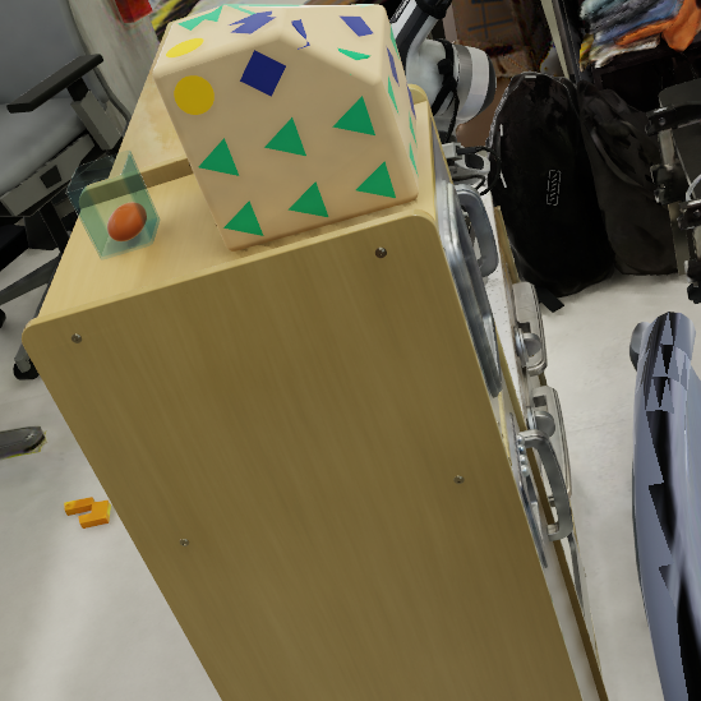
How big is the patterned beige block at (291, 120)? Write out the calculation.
True span ≈ 19.3 cm
Edges: (258, 3), (322, 227)
Span in the image = √((322 − 258)² + (227 − 3)²) = 233 px
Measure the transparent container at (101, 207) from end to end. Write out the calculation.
True span ≈ 9.8 cm
Edges: (93, 160), (132, 251)
Span in the image = √((132 − 93)² + (251 − 160)²) = 99 px
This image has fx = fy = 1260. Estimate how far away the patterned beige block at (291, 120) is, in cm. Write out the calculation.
Depth = focal length × true span ÷ span in the image = 1260 × 19.3 ÷ 233 = 104.4 cm
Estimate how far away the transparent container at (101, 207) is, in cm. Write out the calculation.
Depth = focal length × true span ÷ span in the image = 1260 × 9.8 ÷ 99 = 124.7 cm
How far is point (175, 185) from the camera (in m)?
1.312
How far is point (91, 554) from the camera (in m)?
2.631
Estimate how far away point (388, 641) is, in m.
1.347
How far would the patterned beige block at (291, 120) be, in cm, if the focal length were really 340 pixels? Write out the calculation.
Depth = focal length × true span ÷ span in the image = 340 × 19.3 ÷ 233 = 28.2 cm
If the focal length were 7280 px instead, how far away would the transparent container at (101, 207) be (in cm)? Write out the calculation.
Depth = focal length × true span ÷ span in the image = 7280 × 9.8 ÷ 99 = 720.6 cm
